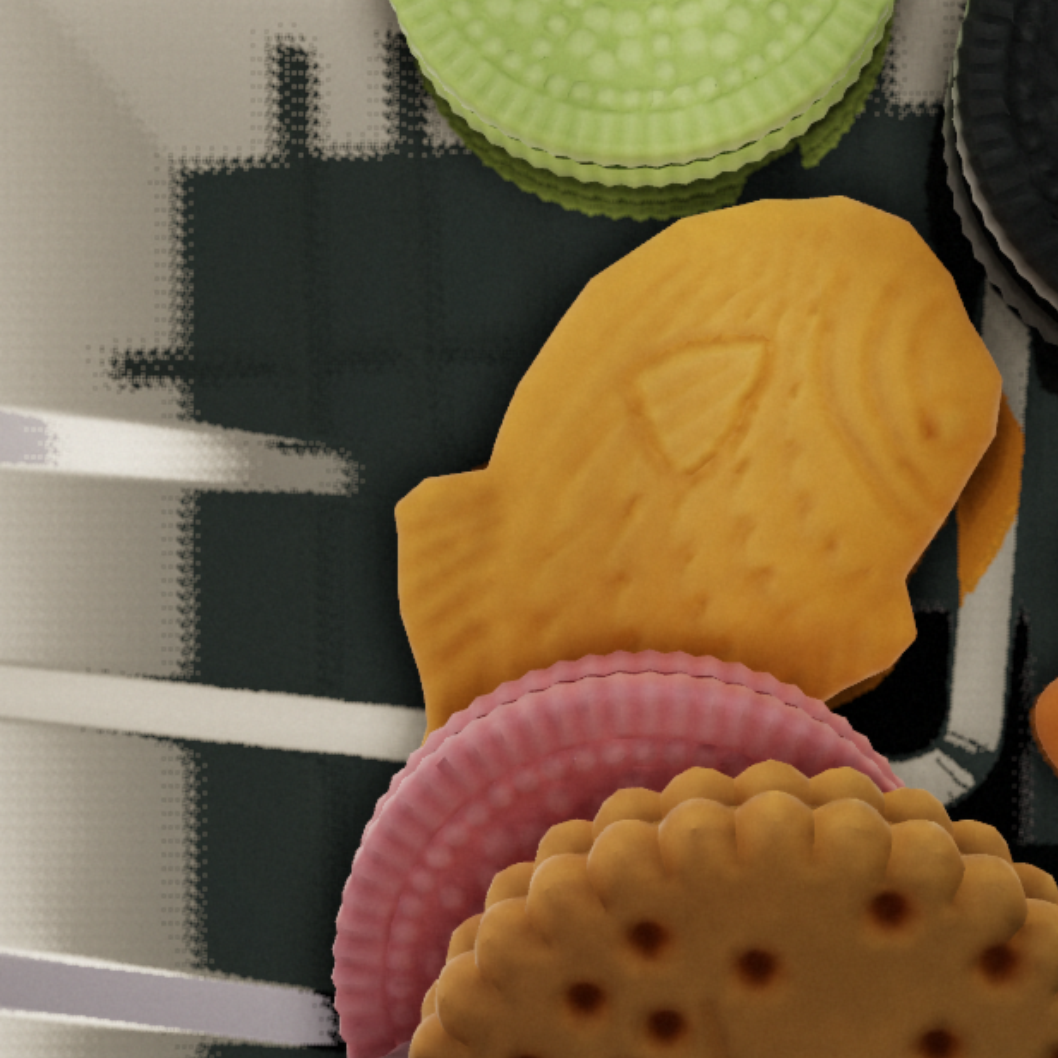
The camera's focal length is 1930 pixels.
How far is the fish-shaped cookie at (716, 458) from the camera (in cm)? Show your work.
Actual size ~ 4.4 cm
Edge pixels: (406, 494), (996, 426)
Size in the image = sqrt((996 - 406)**2 + (494 - 426)**2) = 594 px
Distance = focal length * actual size / size in the image = 1930 * 4.4 / 594 = 14.3 cm
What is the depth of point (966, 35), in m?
0.151
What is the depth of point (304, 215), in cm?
16.4
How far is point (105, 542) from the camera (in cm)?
16.1
